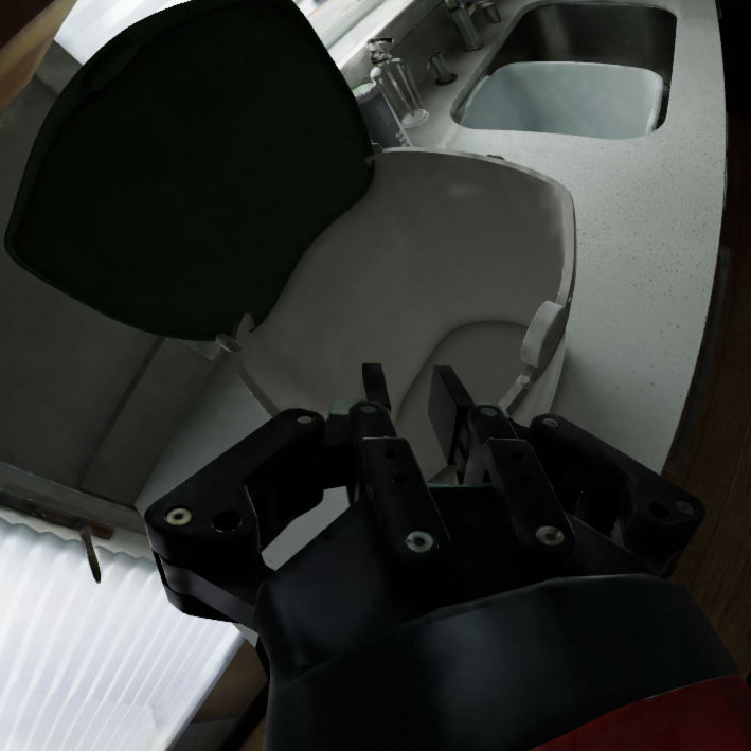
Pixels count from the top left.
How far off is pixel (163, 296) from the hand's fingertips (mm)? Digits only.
200
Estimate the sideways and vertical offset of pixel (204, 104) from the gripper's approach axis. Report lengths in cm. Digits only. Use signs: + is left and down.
(+11.9, -14.3)
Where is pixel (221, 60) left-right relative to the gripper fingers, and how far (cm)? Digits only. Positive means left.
+10.9
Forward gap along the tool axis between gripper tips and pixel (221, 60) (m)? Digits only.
0.182
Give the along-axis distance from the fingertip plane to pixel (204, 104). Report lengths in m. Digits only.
0.173
